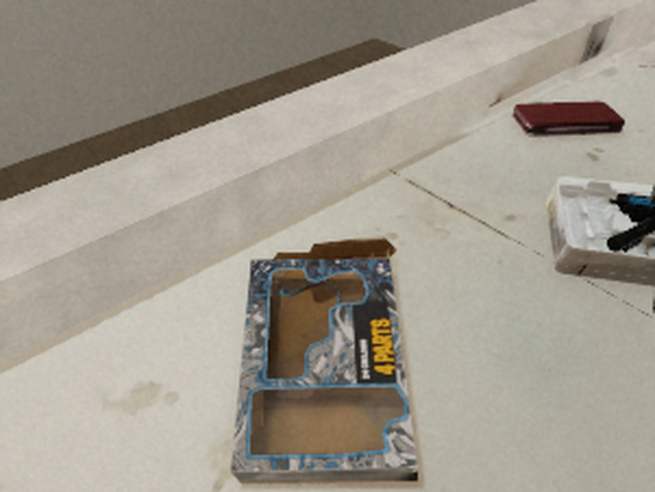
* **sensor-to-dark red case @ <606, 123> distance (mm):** 798
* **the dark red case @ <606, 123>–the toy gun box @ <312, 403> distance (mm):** 674
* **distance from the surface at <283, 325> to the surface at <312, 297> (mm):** 52
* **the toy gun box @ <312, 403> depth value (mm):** 424
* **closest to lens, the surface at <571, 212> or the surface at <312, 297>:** surface at <312, 297>
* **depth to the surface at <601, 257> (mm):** 533
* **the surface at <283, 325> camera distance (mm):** 500
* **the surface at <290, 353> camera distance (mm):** 470
